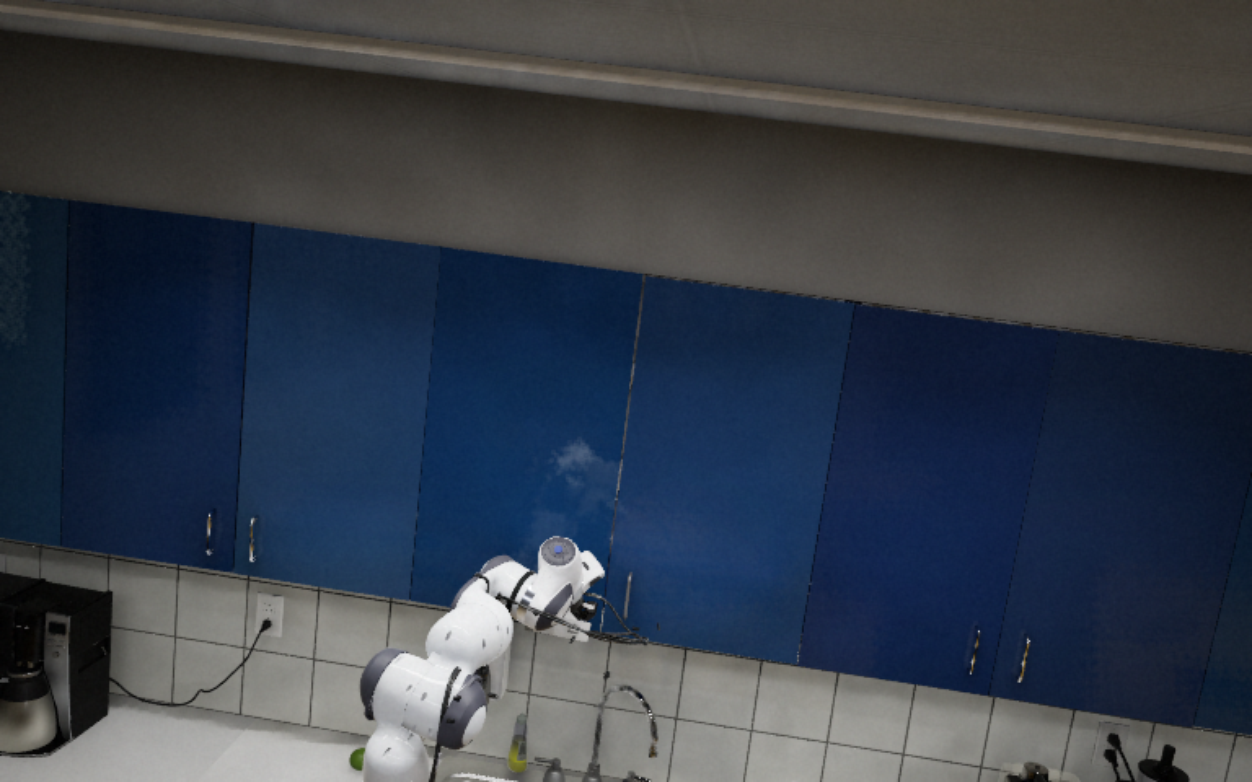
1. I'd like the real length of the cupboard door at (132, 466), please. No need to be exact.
Probably 0.8 m.
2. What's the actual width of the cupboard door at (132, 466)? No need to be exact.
About 0.4 m.
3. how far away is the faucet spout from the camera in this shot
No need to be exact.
Roughly 2.9 m.
